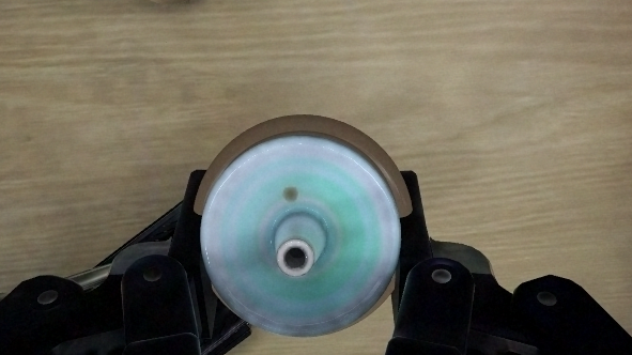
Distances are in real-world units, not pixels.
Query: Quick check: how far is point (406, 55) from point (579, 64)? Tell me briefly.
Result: Around 10.1cm.
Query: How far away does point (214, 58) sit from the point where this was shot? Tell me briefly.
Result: 44.2cm, roughly.
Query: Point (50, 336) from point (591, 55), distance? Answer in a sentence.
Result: It's about 38.5cm.
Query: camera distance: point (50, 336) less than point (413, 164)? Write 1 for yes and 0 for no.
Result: 1
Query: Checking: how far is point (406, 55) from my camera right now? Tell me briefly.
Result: 44.0cm or so.
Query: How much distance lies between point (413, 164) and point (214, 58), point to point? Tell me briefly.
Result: About 13.3cm.
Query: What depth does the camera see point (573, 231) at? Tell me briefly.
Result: Around 44.5cm.
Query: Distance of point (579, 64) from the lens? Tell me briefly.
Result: Maybe 43.9cm.
